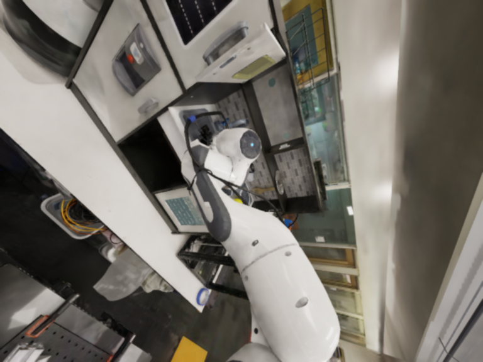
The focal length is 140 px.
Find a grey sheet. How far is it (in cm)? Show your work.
Pixel: (131, 274)
Edge pixels: (109, 266), (135, 290)
Size in the image = √((135 - 109)² + (290 - 266)²) = 35 px
Physical size ≈ 20.2 cm
Distance from the camera = focal length · physical size / size in the image = 140 · 20.2 / 35 = 80.8 cm
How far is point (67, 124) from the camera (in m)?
0.619
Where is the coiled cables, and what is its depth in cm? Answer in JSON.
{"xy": [77, 212], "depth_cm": 79.8}
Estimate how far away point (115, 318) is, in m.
1.267
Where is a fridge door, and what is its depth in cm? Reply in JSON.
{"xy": [135, 75], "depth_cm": 48.1}
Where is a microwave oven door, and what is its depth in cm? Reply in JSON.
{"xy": [228, 65], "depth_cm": 28.2}
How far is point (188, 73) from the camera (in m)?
0.405
